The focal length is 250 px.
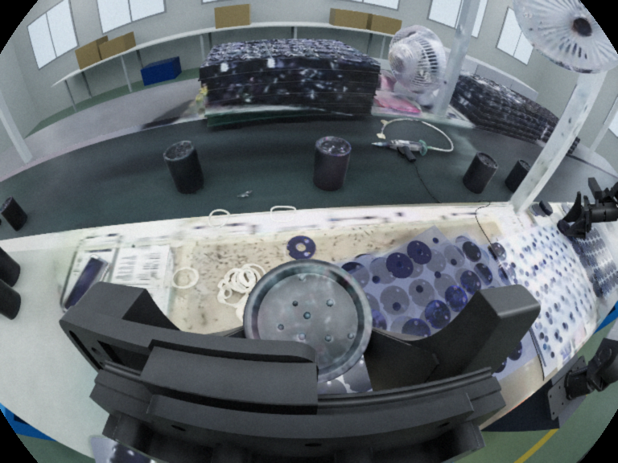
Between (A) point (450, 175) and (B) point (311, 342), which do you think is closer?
(B) point (311, 342)

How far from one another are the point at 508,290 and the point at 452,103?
1270mm

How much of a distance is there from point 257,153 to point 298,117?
0.757ft

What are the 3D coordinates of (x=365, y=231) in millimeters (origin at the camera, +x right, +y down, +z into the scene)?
(101, 1, 431)

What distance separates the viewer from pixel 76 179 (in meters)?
0.528

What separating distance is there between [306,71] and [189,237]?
20.61 inches

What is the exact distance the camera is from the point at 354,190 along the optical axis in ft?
1.751

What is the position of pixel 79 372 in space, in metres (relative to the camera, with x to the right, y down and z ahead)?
(-0.375, 0.230, 0.225)

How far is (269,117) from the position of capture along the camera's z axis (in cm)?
66.5

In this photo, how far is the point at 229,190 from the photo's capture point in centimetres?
51.1

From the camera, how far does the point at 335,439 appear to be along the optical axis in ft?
0.077

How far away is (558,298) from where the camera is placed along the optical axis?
0.336 metres

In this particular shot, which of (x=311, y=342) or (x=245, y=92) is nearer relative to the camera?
(x=311, y=342)

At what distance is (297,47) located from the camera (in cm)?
65.4

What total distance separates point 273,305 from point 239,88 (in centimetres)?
63.9

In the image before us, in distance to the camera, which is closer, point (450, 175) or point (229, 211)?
point (229, 211)

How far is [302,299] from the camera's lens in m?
0.138
